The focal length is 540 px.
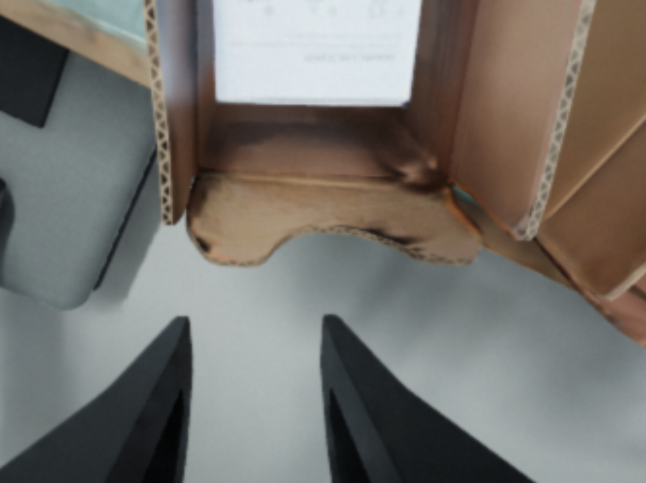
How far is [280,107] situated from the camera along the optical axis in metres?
0.307

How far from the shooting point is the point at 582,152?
0.797 ft

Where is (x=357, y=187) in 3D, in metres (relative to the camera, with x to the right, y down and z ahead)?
(0.013, -0.022, 0.218)

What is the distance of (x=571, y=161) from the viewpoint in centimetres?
24.6

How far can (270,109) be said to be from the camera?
301mm

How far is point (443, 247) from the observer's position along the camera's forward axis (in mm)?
182

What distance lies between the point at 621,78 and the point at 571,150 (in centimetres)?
3.6

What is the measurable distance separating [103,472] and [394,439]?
0.034 meters

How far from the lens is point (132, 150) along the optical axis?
695 millimetres

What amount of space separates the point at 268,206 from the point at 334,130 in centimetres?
9.3

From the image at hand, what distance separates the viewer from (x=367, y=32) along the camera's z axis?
18.8 centimetres

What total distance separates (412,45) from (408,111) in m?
0.090

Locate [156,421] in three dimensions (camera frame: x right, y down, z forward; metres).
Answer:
(-0.025, 0.027, 0.080)

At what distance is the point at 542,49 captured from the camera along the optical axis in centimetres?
16.1

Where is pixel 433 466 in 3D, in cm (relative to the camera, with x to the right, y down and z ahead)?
(1.2, 2.5, 6.4)

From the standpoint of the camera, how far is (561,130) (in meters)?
0.160

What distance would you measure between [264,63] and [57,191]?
0.620 m
